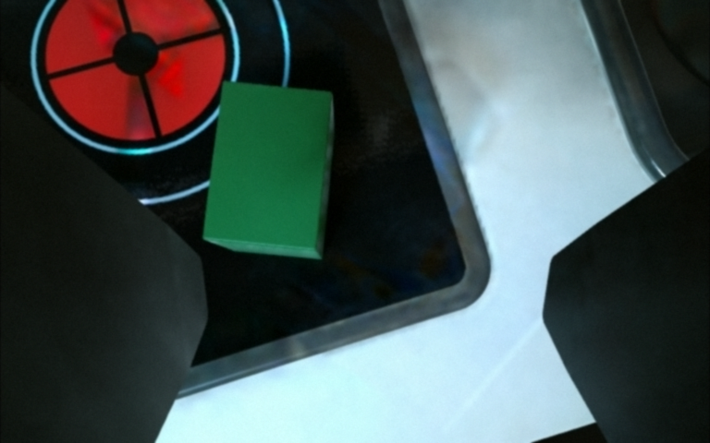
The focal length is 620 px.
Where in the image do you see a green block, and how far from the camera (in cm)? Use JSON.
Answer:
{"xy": [266, 206], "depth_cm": 14.2}

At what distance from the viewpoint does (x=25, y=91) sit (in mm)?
184

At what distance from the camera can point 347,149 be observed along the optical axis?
18.4cm

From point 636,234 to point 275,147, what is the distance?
9.2 cm

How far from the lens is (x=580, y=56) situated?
194 millimetres

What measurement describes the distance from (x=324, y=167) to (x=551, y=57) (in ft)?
0.307

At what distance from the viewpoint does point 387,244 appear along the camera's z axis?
0.181 metres

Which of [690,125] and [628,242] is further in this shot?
[690,125]

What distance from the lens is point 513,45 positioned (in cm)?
19.4

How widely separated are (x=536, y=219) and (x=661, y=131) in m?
0.046

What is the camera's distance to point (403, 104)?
0.186 metres

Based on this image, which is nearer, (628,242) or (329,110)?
(628,242)

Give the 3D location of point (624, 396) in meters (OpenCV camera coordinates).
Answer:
(0.032, 0.020, 0.072)

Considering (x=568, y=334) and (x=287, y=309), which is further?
(x=287, y=309)

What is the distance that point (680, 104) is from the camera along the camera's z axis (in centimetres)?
25.7

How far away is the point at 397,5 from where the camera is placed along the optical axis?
19.0 centimetres

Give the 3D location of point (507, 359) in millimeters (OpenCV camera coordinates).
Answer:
(45, 41, 182)

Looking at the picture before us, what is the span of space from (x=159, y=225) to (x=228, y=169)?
0.222 feet
